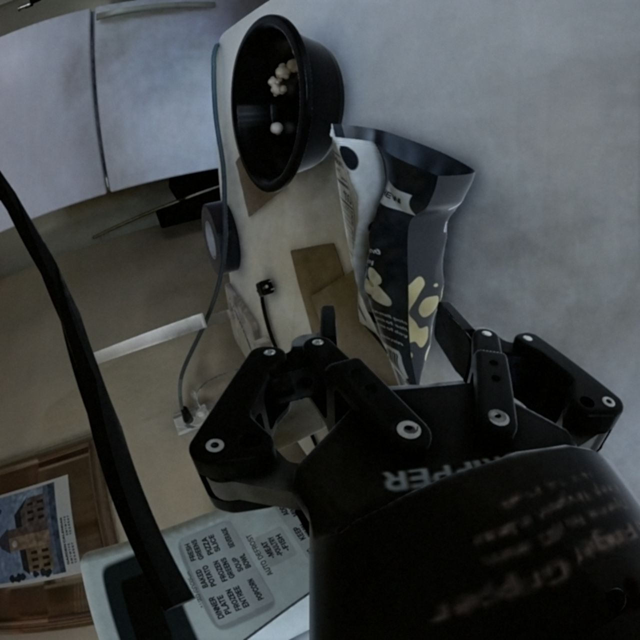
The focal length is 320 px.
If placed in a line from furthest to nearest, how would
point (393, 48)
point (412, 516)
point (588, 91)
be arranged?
1. point (393, 48)
2. point (588, 91)
3. point (412, 516)

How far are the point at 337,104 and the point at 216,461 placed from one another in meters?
0.263

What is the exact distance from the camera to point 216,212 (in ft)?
1.905

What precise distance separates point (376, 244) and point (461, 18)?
0.156 metres

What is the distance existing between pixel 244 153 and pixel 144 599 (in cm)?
40.9

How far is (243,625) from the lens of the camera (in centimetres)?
11.2

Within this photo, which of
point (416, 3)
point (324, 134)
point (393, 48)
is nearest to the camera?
point (416, 3)

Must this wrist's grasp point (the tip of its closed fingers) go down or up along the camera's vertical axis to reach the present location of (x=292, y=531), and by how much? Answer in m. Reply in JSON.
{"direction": "down", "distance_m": 0.130}

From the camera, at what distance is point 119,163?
890mm

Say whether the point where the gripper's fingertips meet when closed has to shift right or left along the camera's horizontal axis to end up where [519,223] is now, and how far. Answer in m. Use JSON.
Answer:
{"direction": "right", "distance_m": 0.075}

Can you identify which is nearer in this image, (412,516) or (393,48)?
(412,516)

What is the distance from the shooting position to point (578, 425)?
0.075 m

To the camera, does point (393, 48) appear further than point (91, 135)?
No

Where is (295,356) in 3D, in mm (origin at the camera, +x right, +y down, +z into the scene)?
(-10, 14, 124)

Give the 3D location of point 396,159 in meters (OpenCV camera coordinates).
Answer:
(0.036, -0.076, 0.135)

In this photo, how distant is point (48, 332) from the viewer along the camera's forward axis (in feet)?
3.211

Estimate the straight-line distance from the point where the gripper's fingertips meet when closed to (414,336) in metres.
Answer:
0.037

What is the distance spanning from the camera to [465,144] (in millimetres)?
157

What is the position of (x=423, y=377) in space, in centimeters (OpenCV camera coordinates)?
(8.9, 5.0, 26.1)

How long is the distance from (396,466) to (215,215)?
60.2 centimetres

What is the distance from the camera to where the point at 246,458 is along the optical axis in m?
0.073

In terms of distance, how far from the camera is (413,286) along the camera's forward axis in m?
0.179

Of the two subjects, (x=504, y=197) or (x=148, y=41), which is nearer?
(x=504, y=197)

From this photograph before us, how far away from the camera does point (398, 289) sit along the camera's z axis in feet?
0.590

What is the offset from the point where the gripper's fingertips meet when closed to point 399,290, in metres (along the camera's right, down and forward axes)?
(0.011, -0.015, 0.008)

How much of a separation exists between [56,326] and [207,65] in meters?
1.182

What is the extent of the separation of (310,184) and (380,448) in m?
0.302
